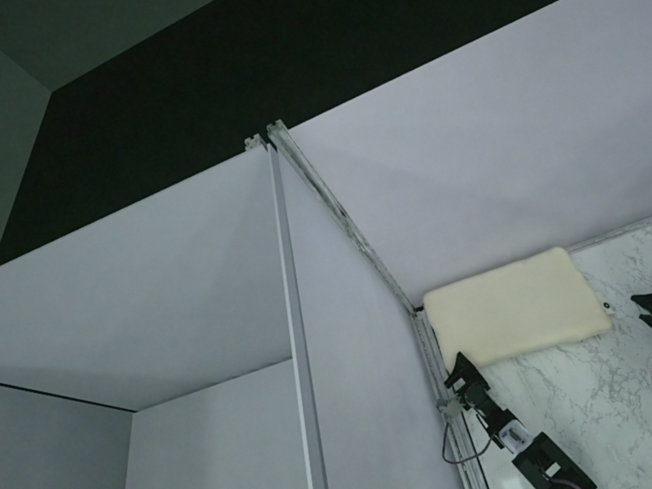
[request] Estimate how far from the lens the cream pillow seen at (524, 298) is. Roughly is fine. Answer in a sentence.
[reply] The cream pillow seen at (524, 298) has a depth from the camera of 50 inches.
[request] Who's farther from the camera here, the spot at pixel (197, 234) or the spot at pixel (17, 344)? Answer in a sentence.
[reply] In terms of distance to the camera, between the spot at pixel (197, 234) and the spot at pixel (17, 344) the larger belongs to the spot at pixel (17, 344).
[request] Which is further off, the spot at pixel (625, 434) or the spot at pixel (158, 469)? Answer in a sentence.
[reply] As for the spot at pixel (625, 434) and the spot at pixel (158, 469), the farther away is the spot at pixel (158, 469).
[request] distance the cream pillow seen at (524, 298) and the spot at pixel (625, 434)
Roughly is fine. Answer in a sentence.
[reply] In the real scene, the cream pillow seen at (524, 298) and the spot at pixel (625, 434) are separated by 17 inches, point to point.
